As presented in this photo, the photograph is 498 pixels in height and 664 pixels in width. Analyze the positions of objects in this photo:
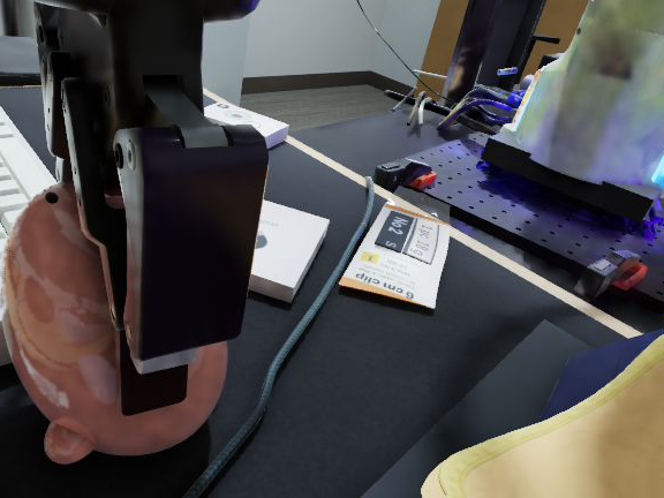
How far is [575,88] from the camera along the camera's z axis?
0.551 meters

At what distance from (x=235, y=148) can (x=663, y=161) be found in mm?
573

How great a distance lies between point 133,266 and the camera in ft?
0.378

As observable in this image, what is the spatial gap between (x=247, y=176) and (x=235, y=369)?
18.0cm

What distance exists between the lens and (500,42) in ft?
3.332

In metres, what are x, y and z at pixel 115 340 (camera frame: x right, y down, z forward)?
(-0.065, 0.027, 0.157)

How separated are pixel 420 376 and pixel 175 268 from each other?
8.26 inches

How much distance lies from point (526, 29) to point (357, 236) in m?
0.845

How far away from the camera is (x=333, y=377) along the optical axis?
11.05 inches

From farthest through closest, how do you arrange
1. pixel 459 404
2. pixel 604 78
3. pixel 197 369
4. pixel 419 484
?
pixel 604 78 → pixel 459 404 → pixel 419 484 → pixel 197 369

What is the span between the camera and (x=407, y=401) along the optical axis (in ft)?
0.912

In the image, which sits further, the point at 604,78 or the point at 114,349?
the point at 604,78

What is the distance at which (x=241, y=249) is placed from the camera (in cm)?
12.1

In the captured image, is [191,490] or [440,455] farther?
[440,455]

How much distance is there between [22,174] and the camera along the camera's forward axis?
0.330 metres

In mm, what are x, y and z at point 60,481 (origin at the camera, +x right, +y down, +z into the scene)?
(-105, 89, 200)

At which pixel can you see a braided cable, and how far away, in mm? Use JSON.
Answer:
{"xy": [229, 451], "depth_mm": 221}

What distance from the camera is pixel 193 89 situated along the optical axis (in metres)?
0.126
